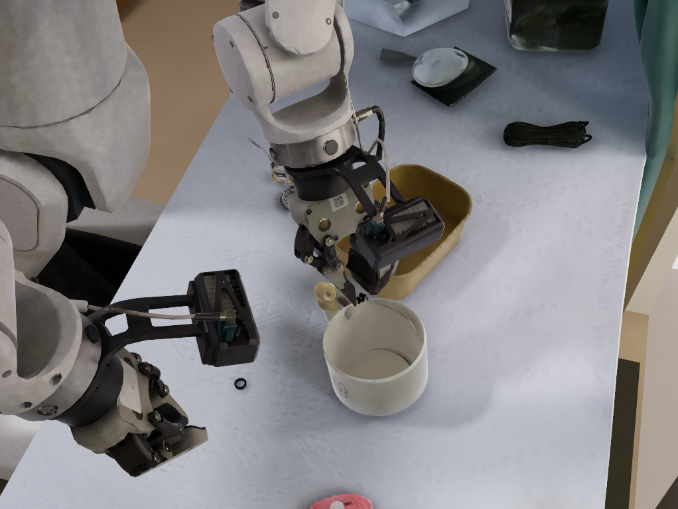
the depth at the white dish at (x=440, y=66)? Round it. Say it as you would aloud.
One hundred fourteen centimetres.
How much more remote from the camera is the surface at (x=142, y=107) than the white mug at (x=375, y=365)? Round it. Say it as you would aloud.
Fourteen centimetres.
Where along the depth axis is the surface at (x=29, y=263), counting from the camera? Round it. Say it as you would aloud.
One hundred twelve centimetres.
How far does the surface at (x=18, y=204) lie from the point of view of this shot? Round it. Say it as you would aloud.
One hundred centimetres.
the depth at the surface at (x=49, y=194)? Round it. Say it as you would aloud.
Ninety-nine centimetres.
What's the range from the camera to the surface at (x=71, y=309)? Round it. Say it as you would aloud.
Fifty centimetres.
